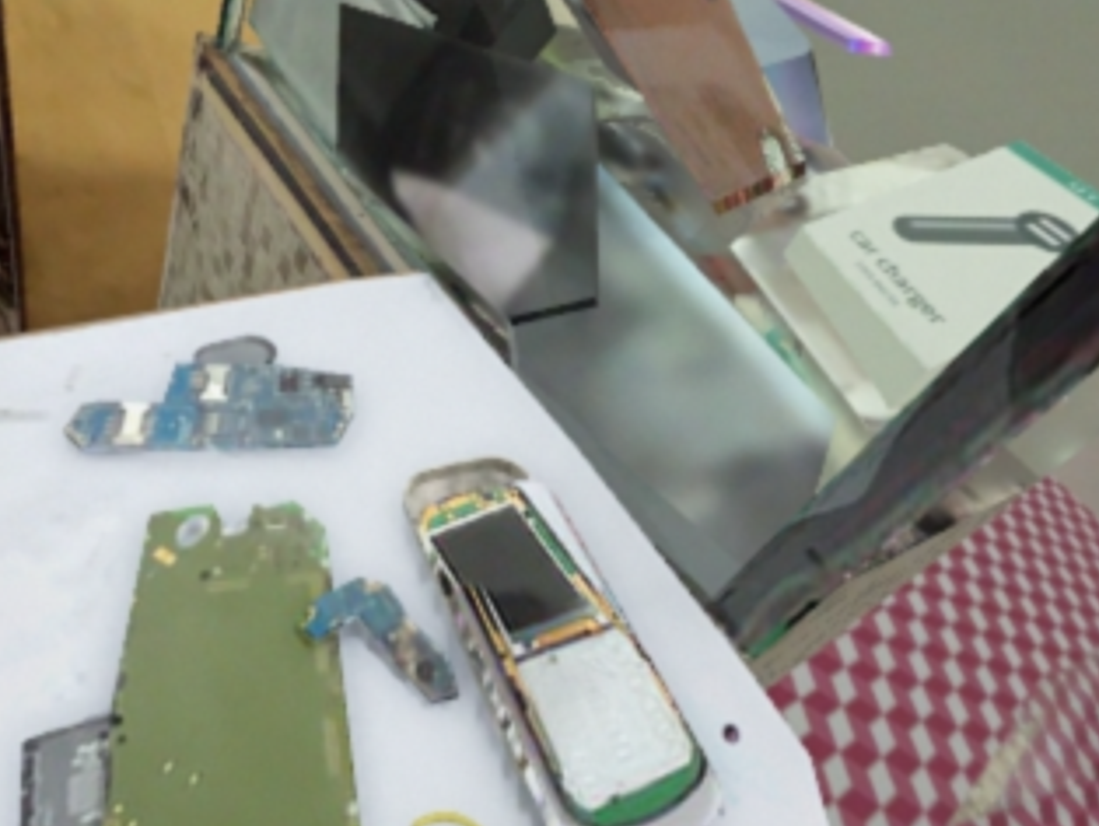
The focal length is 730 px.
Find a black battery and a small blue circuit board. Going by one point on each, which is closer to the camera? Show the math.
Black battery: at (75, 754), depth ≈ 17.2 cm
Small blue circuit board: at (376, 610), depth ≈ 21.6 cm
Compare the depths: 17.2 < 21.6
Closer to the camera: black battery
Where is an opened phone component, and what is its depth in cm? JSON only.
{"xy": [610, 775], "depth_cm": 19.2}
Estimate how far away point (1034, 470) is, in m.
0.567
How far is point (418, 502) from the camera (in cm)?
25.3
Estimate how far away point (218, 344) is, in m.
0.279
